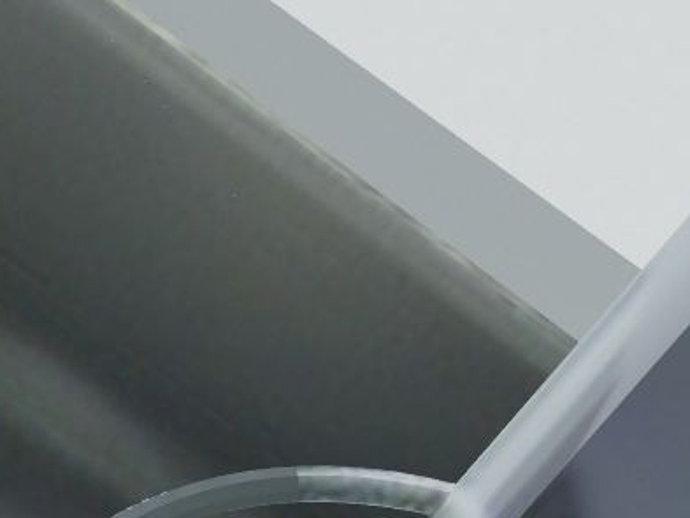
Question: What's the distance from my viewpoint to the grey cable near [232, 492]?
(A) 57.3 cm (B) 105.9 cm
Answer: A

Question: Could you check if the spot at [155, 515] is closer to the camera than 38 cm?
(A) No (B) Yes
Answer: A

Question: is the spot at [213, 508] closer than 31 cm to the camera
(A) No (B) Yes
Answer: A

